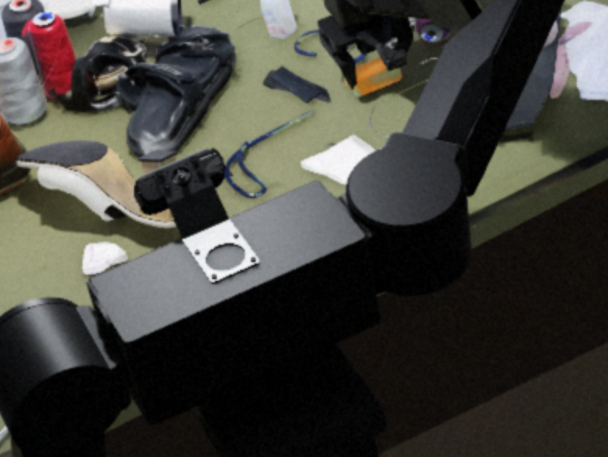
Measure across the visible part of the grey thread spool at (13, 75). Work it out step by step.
True span ≈ 11.6 cm
Edge pixels: (1, 40), (29, 122)
Apparent span = √((29 − 1)² + (122 − 40)²) = 87 px
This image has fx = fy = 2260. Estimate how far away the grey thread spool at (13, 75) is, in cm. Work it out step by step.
Distance from the camera = focal length × true span ÷ apparent span = 2260 × 11.6 ÷ 87 = 301.3 cm
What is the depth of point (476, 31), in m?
2.432
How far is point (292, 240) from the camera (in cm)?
222.5
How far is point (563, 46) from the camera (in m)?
2.879
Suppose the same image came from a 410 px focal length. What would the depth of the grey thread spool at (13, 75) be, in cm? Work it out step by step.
Distance from the camera = focal length × true span ÷ apparent span = 410 × 11.6 ÷ 87 = 54.7 cm
